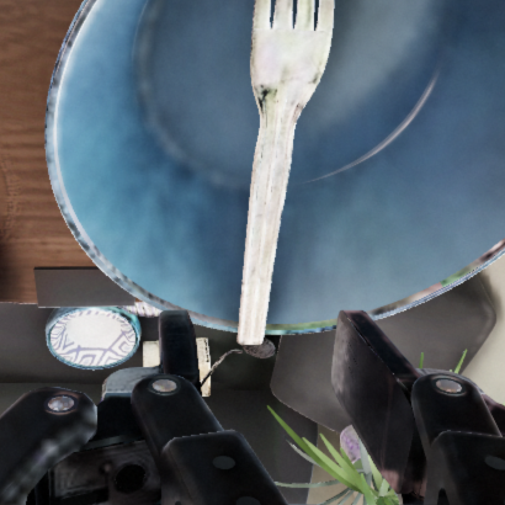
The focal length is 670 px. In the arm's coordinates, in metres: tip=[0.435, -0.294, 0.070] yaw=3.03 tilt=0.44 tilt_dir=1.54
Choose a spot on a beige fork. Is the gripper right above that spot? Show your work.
Beige fork: pixel (277, 60)
Going straight down, the gripper lands at: (206, 95)
Gap right in the picture ≈ 0.019 m
Gap up in the picture ≈ 0.030 m
Picture right, in the arm's axes = (cos(yaw), sin(yaw)) = (cos(3.03), sin(3.03)) = (-0.994, 0.111)
Picture up, in the arm's axes = (-sin(yaw), cos(yaw)) = (-0.111, -0.994)
Move = gap right * picture right + gap up * picture up = 0.019 * (-0.994, 0.111) + 0.030 * (-0.111, -0.994) = (-0.022, -0.028) m
Target = tip + move = (0.435, -0.294) + (-0.022, -0.028) = (0.413, -0.322) m
Length of the move = sqrt((-0.022)^2 + (-0.028)^2) = 0.036 m
Lined up (within 0.02 m)? 0.036 >= 0.02, so no
